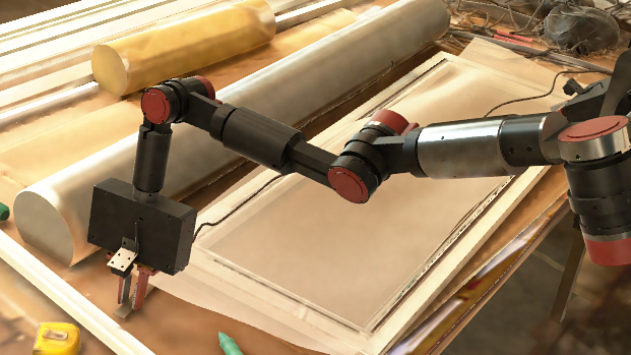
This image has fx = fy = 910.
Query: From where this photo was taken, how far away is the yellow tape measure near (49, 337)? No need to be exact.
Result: 1.2 m
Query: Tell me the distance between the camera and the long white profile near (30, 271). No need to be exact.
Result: 1.3 m
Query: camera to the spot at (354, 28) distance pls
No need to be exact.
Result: 2.0 m
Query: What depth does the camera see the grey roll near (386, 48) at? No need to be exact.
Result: 2.0 m
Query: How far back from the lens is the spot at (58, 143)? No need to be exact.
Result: 1.7 m
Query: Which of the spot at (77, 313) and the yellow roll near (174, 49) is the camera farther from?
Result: the yellow roll near (174, 49)
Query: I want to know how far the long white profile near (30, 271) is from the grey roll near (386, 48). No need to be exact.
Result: 1.0 m
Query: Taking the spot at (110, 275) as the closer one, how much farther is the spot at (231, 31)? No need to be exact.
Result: 0.6 m
